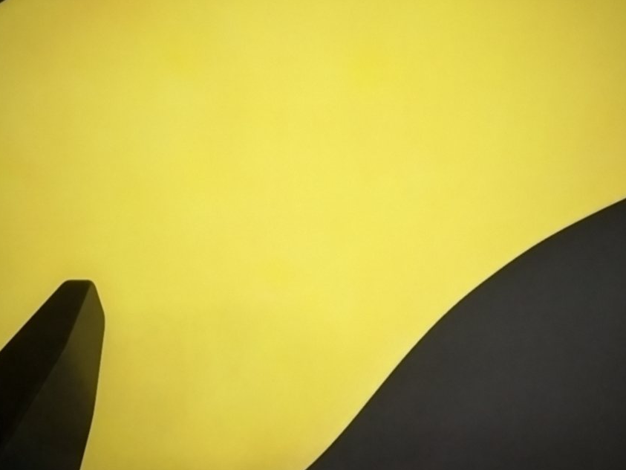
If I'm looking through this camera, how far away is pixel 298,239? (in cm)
Approximately 16 centimeters.

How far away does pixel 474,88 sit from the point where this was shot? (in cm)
Approximately 15 centimeters.

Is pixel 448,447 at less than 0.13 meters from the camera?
Nope.

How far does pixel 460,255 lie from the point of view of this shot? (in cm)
Approximately 17 centimeters.

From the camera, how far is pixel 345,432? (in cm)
Approximately 27 centimeters.

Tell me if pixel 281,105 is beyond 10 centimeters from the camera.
Yep.

